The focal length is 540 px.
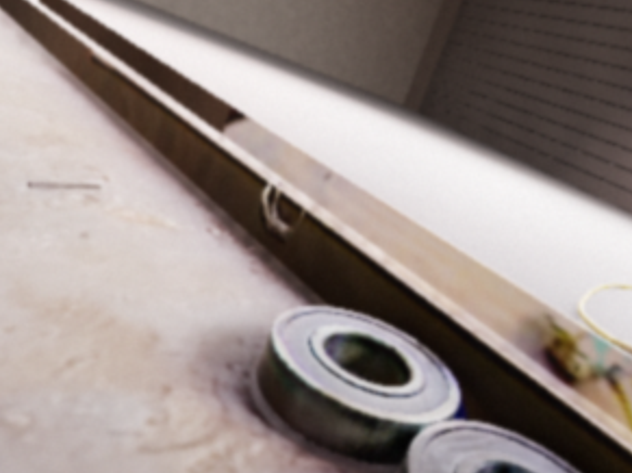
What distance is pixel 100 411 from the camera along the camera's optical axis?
0.210 m

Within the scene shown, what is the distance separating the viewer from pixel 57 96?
64.8 cm

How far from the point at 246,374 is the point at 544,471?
0.142m

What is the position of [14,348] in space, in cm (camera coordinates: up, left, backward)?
(-4.7, 11.7, -23.0)

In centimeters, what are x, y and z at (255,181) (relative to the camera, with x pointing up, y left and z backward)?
(4.0, 4.2, -44.2)

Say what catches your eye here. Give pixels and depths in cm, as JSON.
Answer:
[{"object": "steel bearing ring", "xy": [292, 348], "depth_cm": 24.5}]

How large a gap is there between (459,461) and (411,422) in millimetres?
25

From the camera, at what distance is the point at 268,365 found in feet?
0.796

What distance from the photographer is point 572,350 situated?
35.1cm

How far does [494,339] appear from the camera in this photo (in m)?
0.385

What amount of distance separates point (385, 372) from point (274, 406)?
73 mm

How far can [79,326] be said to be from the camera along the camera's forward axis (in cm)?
25.7

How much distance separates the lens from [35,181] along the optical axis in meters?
0.401

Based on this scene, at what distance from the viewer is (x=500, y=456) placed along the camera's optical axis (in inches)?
8.26
